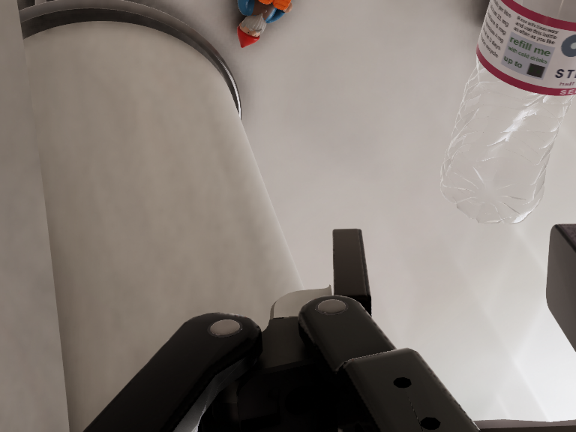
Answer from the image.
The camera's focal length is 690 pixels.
Input: whats the distance to the paper towel holder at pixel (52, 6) from the gripper fingers
Measure in meters.
Output: 0.213
Input: whats the distance to the water bottle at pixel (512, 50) from the gripper fingers
Measure in meters.
Output: 0.198
Input: whats the distance to the spot at pixel (187, 93) from the gripper fingers
Measure in meters.
Output: 0.156
